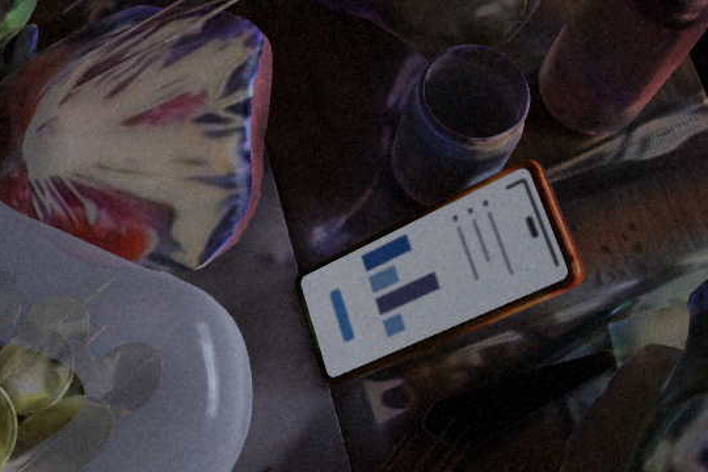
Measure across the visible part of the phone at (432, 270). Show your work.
True size ≈ 7.7 cm
Opposite edges: (409, 216), (460, 336)
Size in the image = √((460 - 409)² + (336 - 216)²) = 130 px
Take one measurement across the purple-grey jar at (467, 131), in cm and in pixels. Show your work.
True size ≈ 7.0 cm
Opposite edges: (406, 101), (511, 153)
Size in the image = √((511 - 406)² + (153 - 101)²) = 117 px
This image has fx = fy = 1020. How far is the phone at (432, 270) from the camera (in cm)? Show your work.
Distance from the camera = focal length · true size / size in the image = 1020 · 7.7 / 130 = 60.4 cm
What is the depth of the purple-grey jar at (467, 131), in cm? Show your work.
Distance from the camera = focal length · true size / size in the image = 1020 · 7.0 / 117 = 61.0 cm
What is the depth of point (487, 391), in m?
0.631
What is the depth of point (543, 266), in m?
0.550
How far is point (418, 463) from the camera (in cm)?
61.1
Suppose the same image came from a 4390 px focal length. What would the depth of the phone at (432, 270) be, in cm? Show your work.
Distance from the camera = focal length · true size / size in the image = 4390 · 7.7 / 130 = 260.0 cm
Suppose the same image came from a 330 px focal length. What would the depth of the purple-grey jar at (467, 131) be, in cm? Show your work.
Distance from the camera = focal length · true size / size in the image = 330 · 7.0 / 117 = 19.7 cm
